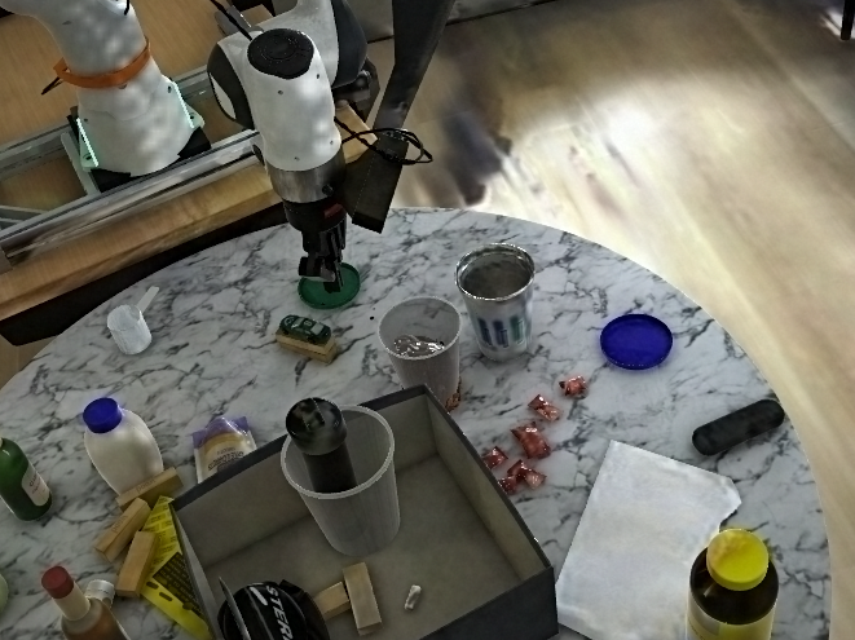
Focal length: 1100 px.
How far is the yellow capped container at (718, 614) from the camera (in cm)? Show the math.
True size ≈ 7.5 cm
Endpoints: (687, 609), (771, 623)
Size in the image = √((771 - 687)² + (623 - 609)²) = 85 px
Distance from the camera = focal length × true size / size in the image = 1100 × 7.5 / 85 = 97.1 cm
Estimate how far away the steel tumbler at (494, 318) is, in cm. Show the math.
True size ≈ 14.5 cm
Endpoints: (494, 243), (494, 360)
Size in the image = 360 - 243 = 117 px
Distance from the camera = focal length × true size / size in the image = 1100 × 14.5 / 117 = 136.3 cm
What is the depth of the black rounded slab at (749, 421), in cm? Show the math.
True size ≈ 11.1 cm
Endpoints: (694, 446), (782, 407)
Size in the image = √((782 - 694)² + (446 - 407)²) = 96 px
Distance from the camera = focal length × true size / size in the image = 1100 × 11.1 / 96 = 127.2 cm
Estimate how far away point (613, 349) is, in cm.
134.5
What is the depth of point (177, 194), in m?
1.590
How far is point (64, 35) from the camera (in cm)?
140.6
